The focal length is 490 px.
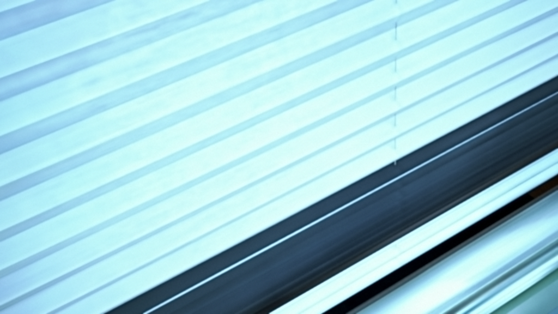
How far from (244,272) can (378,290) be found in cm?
111.3

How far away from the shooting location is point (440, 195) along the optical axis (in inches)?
24.53

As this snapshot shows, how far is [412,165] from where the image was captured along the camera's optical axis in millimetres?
560

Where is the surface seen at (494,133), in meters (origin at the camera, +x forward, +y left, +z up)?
(0.606, -0.265, 0.029)

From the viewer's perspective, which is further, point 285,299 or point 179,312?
point 285,299

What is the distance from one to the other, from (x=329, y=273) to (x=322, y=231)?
0.071m

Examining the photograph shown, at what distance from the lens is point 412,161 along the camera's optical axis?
1.842 feet

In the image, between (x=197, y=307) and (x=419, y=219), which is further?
(x=419, y=219)

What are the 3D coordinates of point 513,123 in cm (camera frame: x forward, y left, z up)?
(61.3, -29.2, 4.2)

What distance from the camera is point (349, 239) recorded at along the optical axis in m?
0.582

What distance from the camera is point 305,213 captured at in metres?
0.527

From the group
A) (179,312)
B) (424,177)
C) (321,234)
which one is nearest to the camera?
(179,312)

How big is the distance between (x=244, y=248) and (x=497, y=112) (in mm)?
345

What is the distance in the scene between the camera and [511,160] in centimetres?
65.9

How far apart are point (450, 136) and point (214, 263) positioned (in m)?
0.308

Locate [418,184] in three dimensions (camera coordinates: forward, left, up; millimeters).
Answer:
(589, -167, -33)

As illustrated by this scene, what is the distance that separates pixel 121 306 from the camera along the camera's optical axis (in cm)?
47.6

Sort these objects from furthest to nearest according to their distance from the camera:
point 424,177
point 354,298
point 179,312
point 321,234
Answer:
point 354,298, point 424,177, point 321,234, point 179,312

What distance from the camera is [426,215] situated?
628 millimetres

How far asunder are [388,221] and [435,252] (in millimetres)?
1117

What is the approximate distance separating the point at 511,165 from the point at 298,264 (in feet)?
1.077

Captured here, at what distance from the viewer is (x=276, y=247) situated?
529 mm

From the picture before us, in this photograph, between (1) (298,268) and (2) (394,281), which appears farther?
(2) (394,281)
